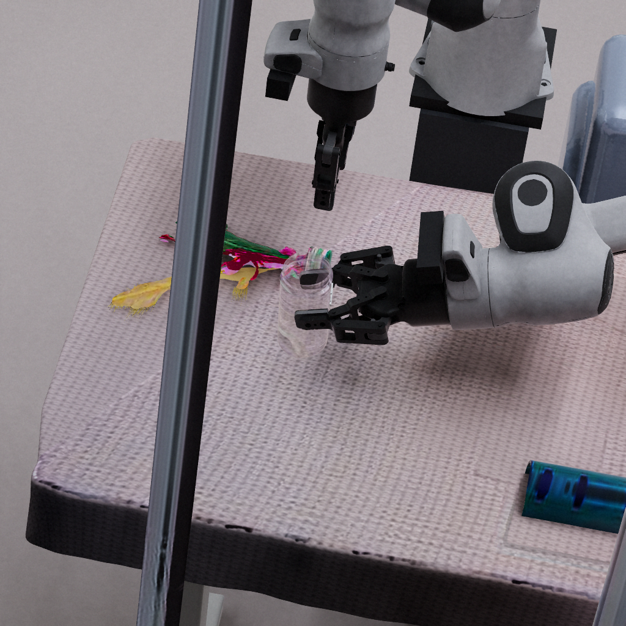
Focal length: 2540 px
From the look of it, the clear plastic container at <290, 293> is 9.1 feet from the camera.
The distance between the lens and the teal half cylinder at <576, 490> is 8.8 feet.
Measured from the camera, the farther of the surface at <53, 571> and the surface at <13, 35> is the surface at <13, 35>.
The distance between the lens and the surface at <132, 608> is 11.5 feet.
The straight-line distance between the teal half cylinder at <576, 490> and the clear plastic container at <290, 293> is 1.2 feet.
A string stretched from the surface at <53, 571> to the surface at <13, 35> would measure 4.2 feet.
